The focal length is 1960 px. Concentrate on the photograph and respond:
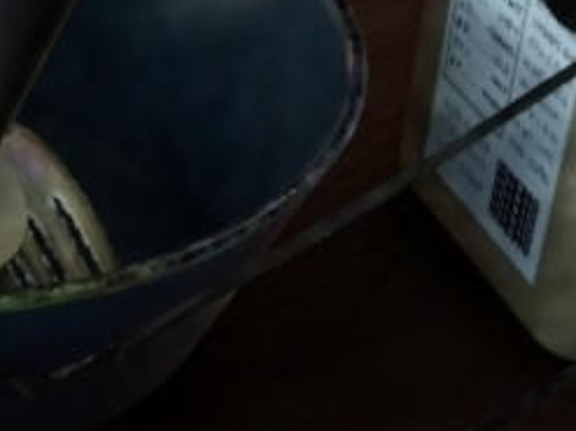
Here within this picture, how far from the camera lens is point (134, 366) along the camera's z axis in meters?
0.368

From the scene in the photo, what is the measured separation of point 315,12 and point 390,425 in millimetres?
89

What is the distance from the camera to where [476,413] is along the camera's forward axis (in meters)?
0.410

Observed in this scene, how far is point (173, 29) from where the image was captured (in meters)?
0.452

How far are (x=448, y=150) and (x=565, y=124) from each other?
116 mm

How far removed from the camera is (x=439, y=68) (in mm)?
443

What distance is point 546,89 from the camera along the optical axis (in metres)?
0.288

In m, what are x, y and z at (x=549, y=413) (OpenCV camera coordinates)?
(0.055, 0.042, 0.412)

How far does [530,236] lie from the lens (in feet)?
1.374

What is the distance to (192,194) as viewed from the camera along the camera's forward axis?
0.444m

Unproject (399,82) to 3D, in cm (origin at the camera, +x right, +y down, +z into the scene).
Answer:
(2.9, -3.5, 51.3)

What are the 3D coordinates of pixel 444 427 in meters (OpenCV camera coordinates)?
(0.032, 0.044, 0.405)

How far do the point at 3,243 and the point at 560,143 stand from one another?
0.114m

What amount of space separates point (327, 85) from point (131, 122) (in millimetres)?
72

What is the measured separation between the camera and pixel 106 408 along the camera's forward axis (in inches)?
14.98

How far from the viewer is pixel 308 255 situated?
44.9 cm
